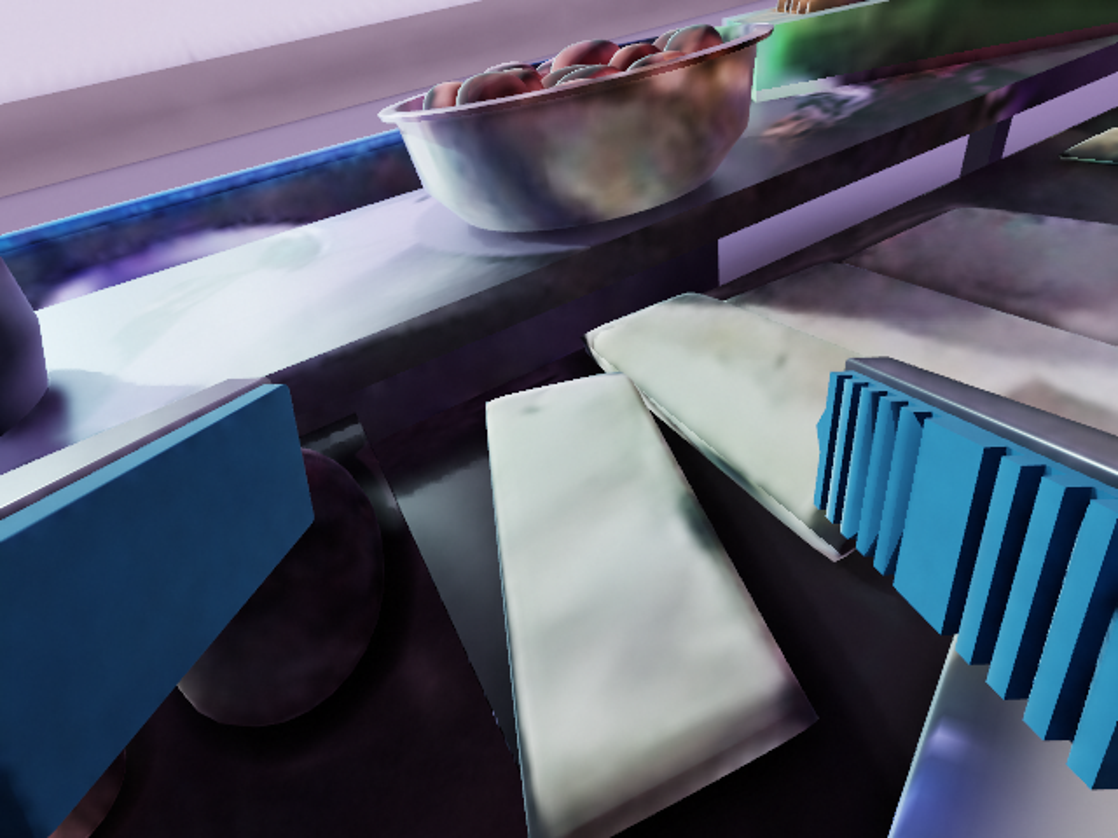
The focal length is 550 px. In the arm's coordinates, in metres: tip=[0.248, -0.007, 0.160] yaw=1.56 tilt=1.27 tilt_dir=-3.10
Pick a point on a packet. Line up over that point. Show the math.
Packet: at (579, 517)
Going straight down, the gripper lands at: (627, 719)
Offset right in the picture ≈ -0.008 m
Offset up in the picture ≈ 0.065 m
Picture right, in the arm's axes = (cos(yaw), sin(yaw)) = (cos(1.56), sin(1.56)) = (0.011, 1.000)
Picture up, in the arm's axes = (-sin(yaw), cos(yaw)) = (-1.000, 0.011)
Move = offset right × picture right + offset up × picture up = -0.008 × (0.011, 1.000) + 0.065 × (-1.000, 0.011) = (-0.065, -0.007) m
Target = tip + move = (0.248, -0.007) + (-0.065, -0.007) = (0.183, -0.014) m
Length of the move = √((-0.065)² + (-0.007)²) = 0.065 m
Lined up before moving (within 0.02 m)? 0.065 ≥ 0.02, so no
